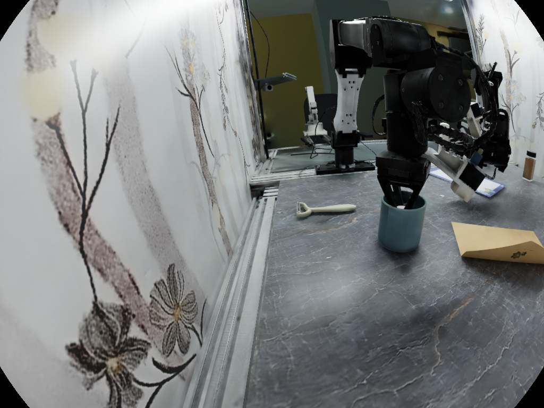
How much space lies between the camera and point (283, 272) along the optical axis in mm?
302

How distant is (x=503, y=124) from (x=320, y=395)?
2.047ft

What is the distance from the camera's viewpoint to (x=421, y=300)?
0.202 metres

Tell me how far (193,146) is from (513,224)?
2.113 feet

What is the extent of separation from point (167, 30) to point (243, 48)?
653 mm

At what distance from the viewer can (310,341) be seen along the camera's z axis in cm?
19.3

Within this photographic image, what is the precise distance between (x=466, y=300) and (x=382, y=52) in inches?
12.54

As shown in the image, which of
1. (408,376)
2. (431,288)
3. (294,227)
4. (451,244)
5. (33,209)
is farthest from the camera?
(294,227)

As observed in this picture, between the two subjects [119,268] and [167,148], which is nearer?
[119,268]

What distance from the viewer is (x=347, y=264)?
0.965 ft

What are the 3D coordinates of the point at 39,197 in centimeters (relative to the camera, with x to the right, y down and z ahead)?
(-13.9, -0.4, 7.7)

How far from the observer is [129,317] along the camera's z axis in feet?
0.466

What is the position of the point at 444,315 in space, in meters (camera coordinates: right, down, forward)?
(0.197, 0.127, 0.172)

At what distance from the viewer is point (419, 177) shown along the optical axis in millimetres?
229

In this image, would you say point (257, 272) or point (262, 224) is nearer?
point (257, 272)

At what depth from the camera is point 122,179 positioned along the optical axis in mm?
160

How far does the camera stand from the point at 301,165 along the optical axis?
791 millimetres
